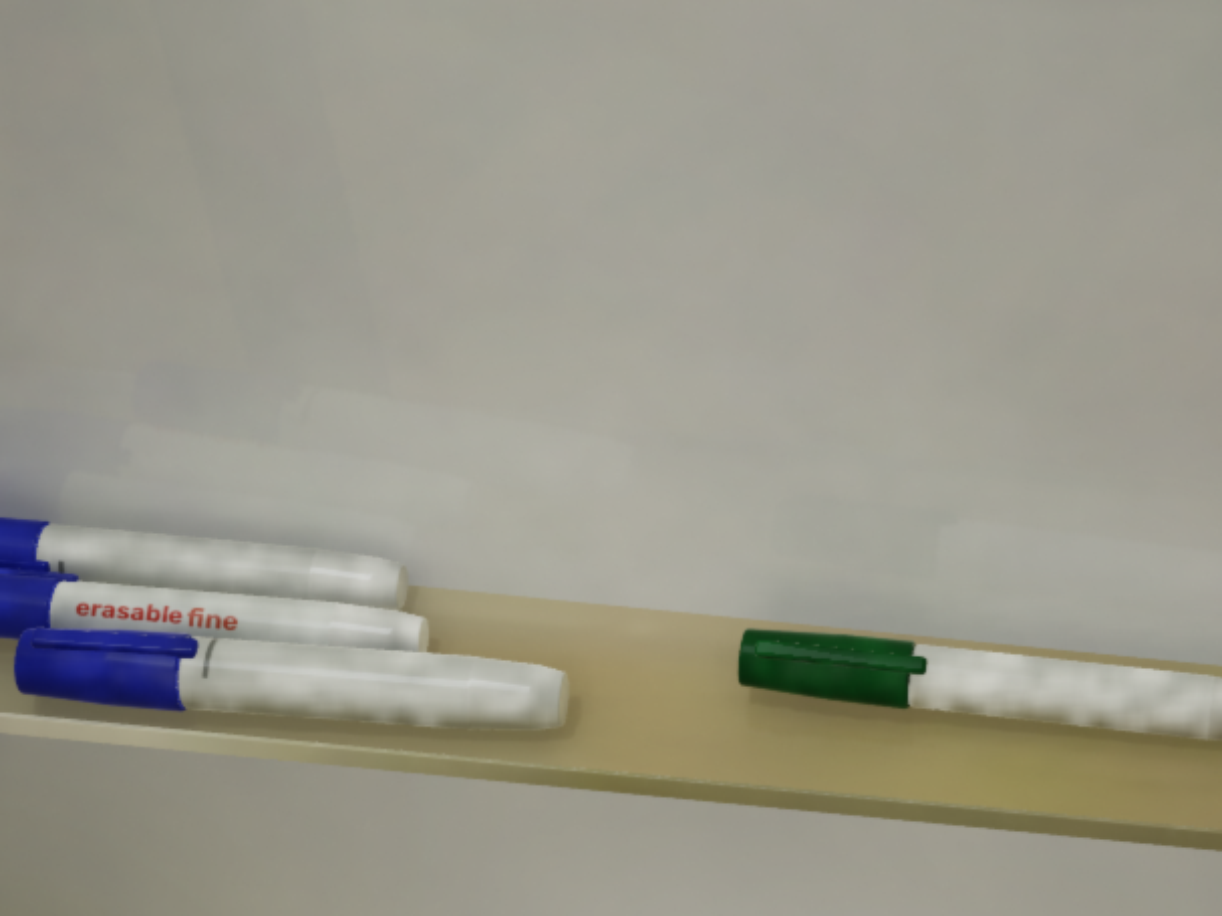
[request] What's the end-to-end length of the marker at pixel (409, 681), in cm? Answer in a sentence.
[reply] At its longest, the marker at pixel (409, 681) measures roughly 9.9 centimetres.
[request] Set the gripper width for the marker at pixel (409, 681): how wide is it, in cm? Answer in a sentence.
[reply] The marker at pixel (409, 681) measures 1.8 centimetres across.
